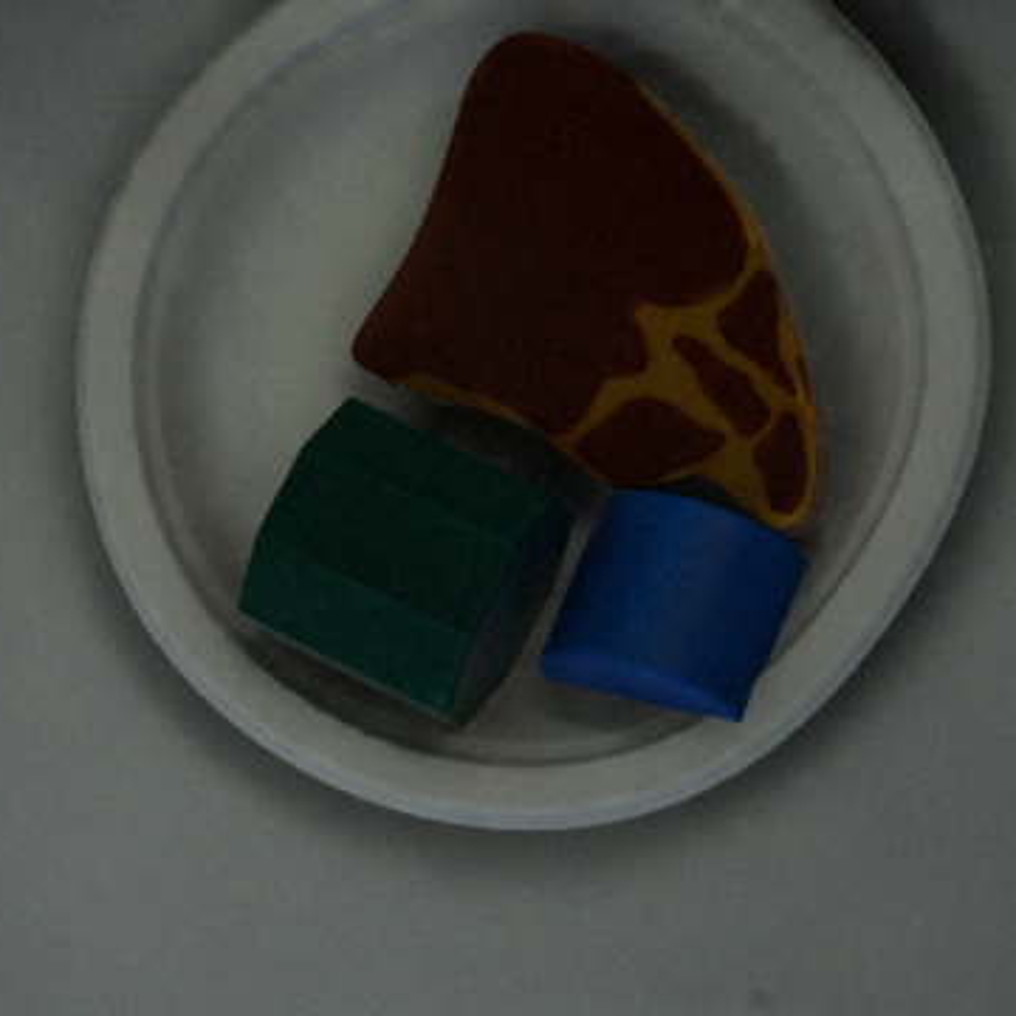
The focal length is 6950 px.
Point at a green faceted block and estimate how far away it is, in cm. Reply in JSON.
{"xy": [345, 565], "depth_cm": 111.1}
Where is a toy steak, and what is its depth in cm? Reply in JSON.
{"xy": [506, 289], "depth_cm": 114.2}
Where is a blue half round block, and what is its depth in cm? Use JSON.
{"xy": [687, 582], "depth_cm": 111.8}
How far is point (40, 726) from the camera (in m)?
1.160
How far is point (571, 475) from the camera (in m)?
1.148
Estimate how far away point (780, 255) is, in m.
1.148
